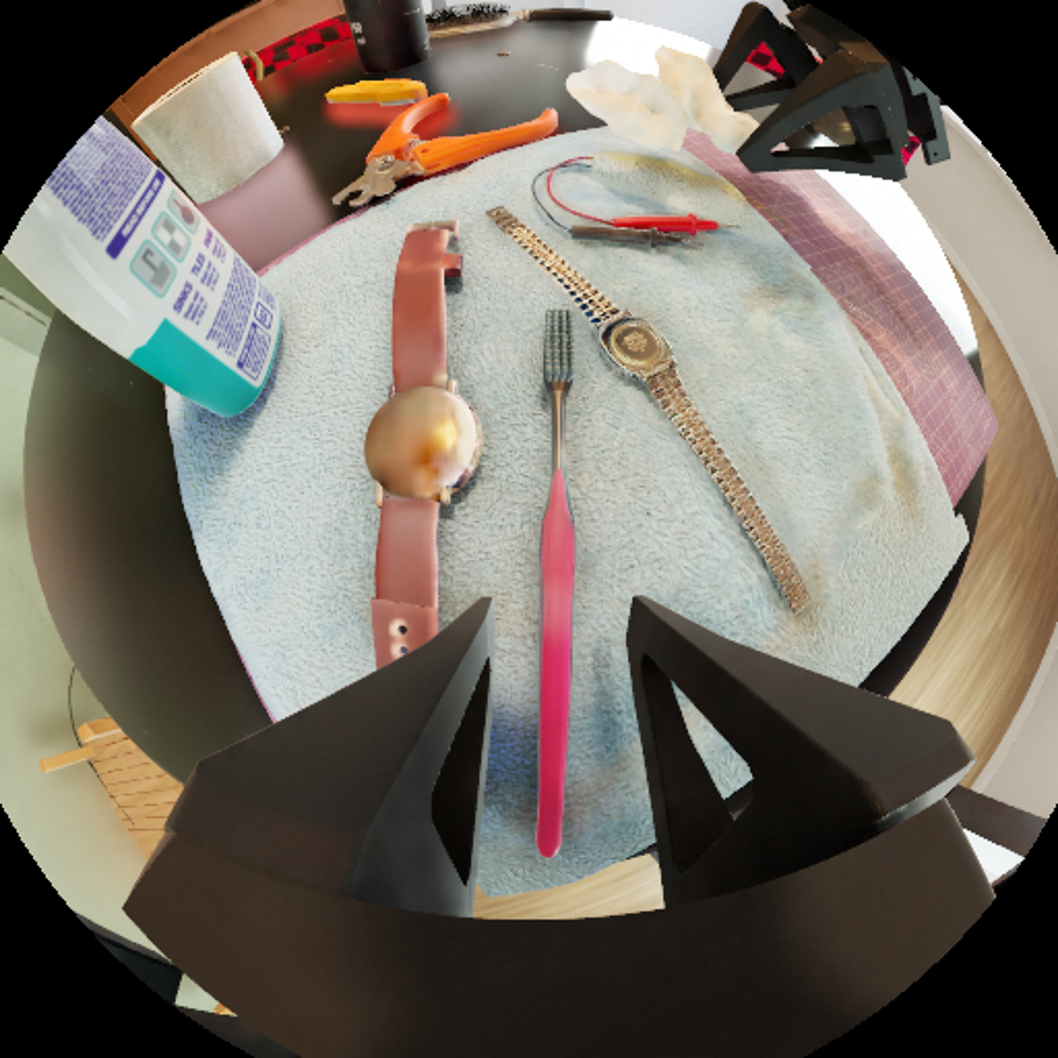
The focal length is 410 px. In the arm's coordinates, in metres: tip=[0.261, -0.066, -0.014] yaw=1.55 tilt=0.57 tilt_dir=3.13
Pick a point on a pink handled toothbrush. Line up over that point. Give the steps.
Pink handled toothbrush: pixel (565, 536)
Going straight down, the gripper lands at: (557, 611)
Offset right in the image ≈ 0.003 m
Offset up in the image ≈ 0.022 m
Image right, in the arm's axes = (cos(yaw), sin(yaw)) = (cos(1.55), sin(1.55)) = (0.021, 1.000)
Image up, in the arm's axes = (-sin(yaw), cos(yaw)) = (-1.000, 0.021)
Move = offset right * image right + offset up * image up = 0.003 * (0.021, 1.000) + 0.022 * (-1.000, 0.021) = (-0.022, 0.003) m
Goal = tip + move = (0.261, -0.066) + (-0.022, 0.003) = (0.239, -0.063) m
Length of the move = sqrt((-0.022)^2 + 0.003^2) = 0.022 m
Lined up before the move (within 0.02 m)? 0.022 >= 0.02, so no
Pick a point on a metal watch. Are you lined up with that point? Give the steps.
Metal watch: pixel (618, 341)
Going straight down, the gripper lands at: (557, 611)
Offset right in the image ≈ 0.024 m
Offset up in the image ≈ 0.092 m
Image right, in the arm's axes = (cos(yaw), sin(yaw)) = (cos(1.55), sin(1.55)) = (0.021, 1.000)
Image up, in the arm's axes = (-sin(yaw), cos(yaw)) = (-1.000, 0.021)
Move = offset right * image right + offset up * image up = 0.024 * (0.021, 1.000) + 0.092 * (-1.000, 0.021) = (-0.091, 0.026) m
Goal = tip + move = (0.261, -0.066) + (-0.091, 0.026) = (0.170, -0.040) m
Length of the move = sqrt((-0.091)^2 + 0.026^2) = 0.095 m
Lined up (within 0.02 m)? 0.095 >= 0.02, so no
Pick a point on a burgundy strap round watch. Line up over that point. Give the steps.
Burgundy strap round watch: pixel (439, 451)
Going straight down, the gripper lands at: (557, 611)
Offset right in the image ≈ -0.036 m
Offset up in the image ≈ 0.048 m
Image right, in the arm's axes = (cos(yaw), sin(yaw)) = (cos(1.55), sin(1.55)) = (0.021, 1.000)
Image up, in the arm's axes = (-sin(yaw), cos(yaw)) = (-1.000, 0.021)
Move = offset right * image right + offset up * image up = -0.036 * (0.021, 1.000) + 0.048 * (-1.000, 0.021) = (-0.049, -0.035) m
Goal = tip + move = (0.261, -0.066) + (-0.049, -0.035) = (0.212, -0.101) m
Length of the move = sqrt((-0.049)^2 + (-0.035)^2) = 0.060 m
Lined up before the move (within 0.02 m)? 0.060 >= 0.02, so no
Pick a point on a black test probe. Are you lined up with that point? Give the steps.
Black test probe: pixel (612, 236)
Going straight down, the gripper lands at: (557, 611)
Offset right in the image ≈ 0.028 m
Offset up in the image ≈ 0.150 m
Image right, in the arm's axes = (cos(yaw), sin(yaw)) = (cos(1.55), sin(1.55)) = (0.021, 1.000)
Image up, in the arm's axes = (-sin(yaw), cos(yaw)) = (-1.000, 0.021)
Move = offset right * image right + offset up * image up = 0.028 * (0.021, 1.000) + 0.150 * (-1.000, 0.021) = (-0.149, 0.031) m
Goal = tip + move = (0.261, -0.066) + (-0.149, 0.031) = (0.112, -0.035) m
Length of the move = sqrt((-0.149)^2 + 0.031^2) = 0.152 m
Lined up (within 0.02 m)? 0.152 >= 0.02, so no
